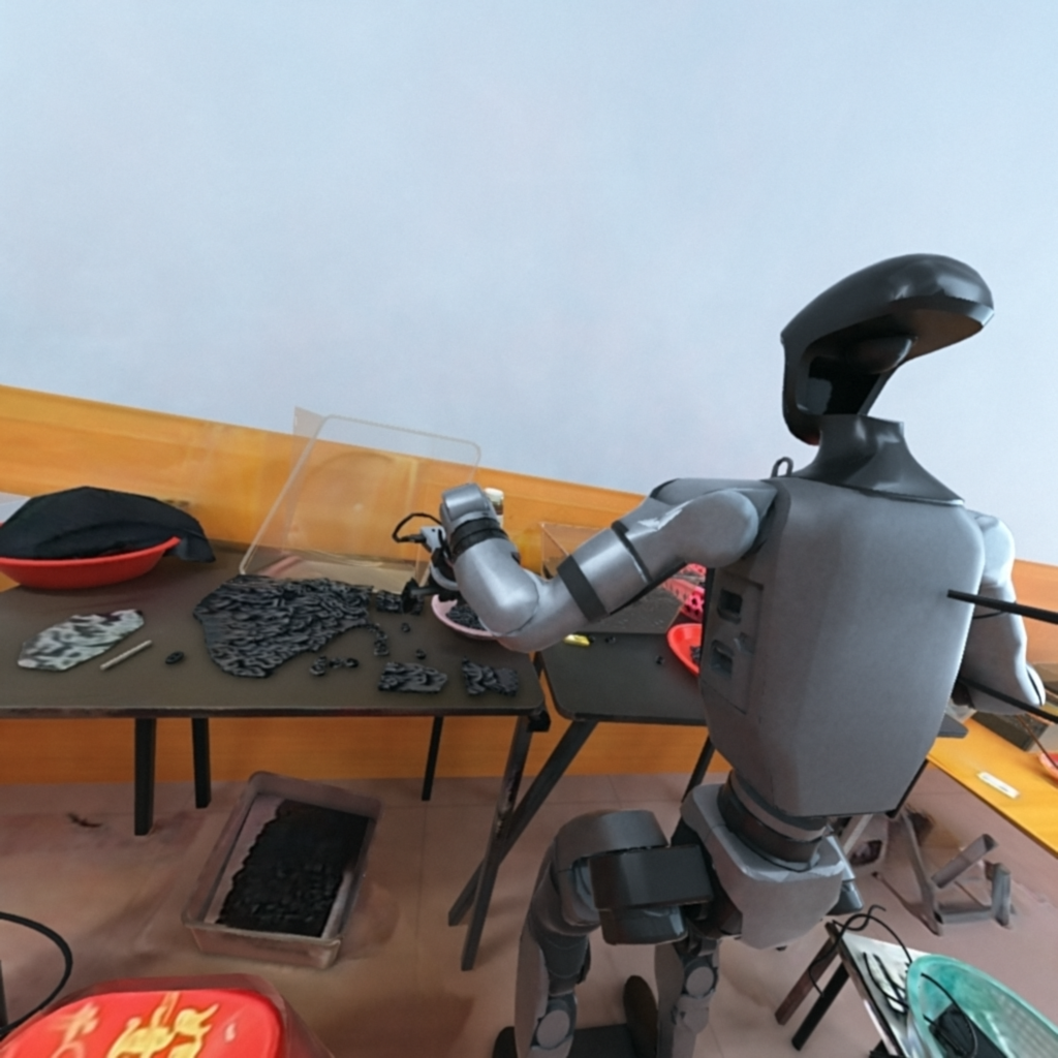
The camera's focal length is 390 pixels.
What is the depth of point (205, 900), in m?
0.78
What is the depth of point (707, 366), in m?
0.95
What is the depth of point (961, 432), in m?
1.16
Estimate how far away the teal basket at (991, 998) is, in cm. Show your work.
Actual size ≈ 16.3 cm
Opposite edges: (909, 1044), (962, 961)
Size in pixels = √((962 − 909)² + (1044 − 961)²) = 98 px
Depth = focal length × actual size ÷ size in pixels = 390 × 16.3 ÷ 98 = 64.9 cm
